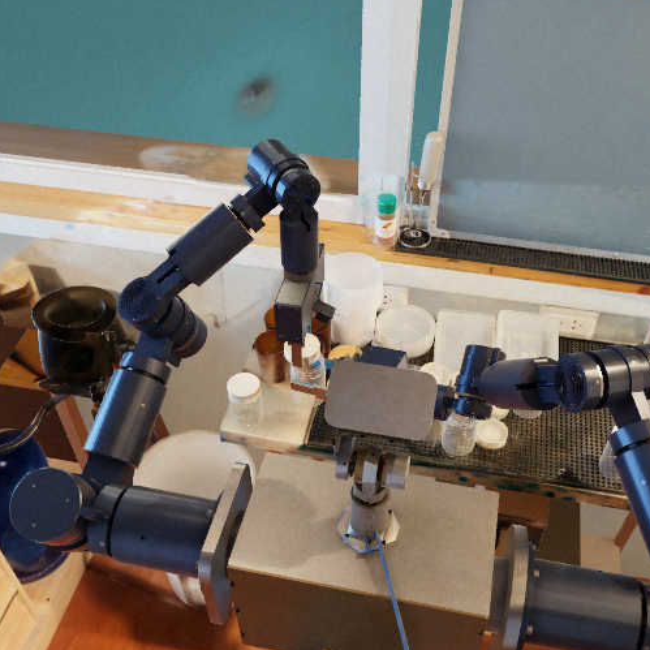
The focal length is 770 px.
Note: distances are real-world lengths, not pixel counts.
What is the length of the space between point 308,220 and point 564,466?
2.233 feet

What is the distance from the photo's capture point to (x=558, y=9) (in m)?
1.309

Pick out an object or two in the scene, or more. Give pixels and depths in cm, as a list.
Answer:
- grey board (532, 145): 146.5 cm
- black mat (601, 268): 156.3 cm

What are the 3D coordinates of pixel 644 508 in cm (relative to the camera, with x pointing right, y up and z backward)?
(36.9, -21.2, -87.5)

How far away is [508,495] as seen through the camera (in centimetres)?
151.9

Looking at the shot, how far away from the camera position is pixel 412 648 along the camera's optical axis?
0.883 metres

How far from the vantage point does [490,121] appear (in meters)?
1.454

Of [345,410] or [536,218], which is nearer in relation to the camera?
[345,410]

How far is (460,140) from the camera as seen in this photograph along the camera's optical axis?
148.9cm

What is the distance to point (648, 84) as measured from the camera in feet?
4.432

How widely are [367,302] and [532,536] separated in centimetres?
57.1

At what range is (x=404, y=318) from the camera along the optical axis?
1.631 m

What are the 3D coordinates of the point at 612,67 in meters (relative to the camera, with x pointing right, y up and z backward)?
(0.490, 0.437, -1.346)

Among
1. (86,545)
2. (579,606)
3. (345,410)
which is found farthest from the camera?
(86,545)

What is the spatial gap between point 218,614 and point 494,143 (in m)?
0.992

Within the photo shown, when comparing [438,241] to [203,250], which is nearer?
[203,250]

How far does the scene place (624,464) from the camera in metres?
0.903

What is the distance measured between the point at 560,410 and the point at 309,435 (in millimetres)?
494
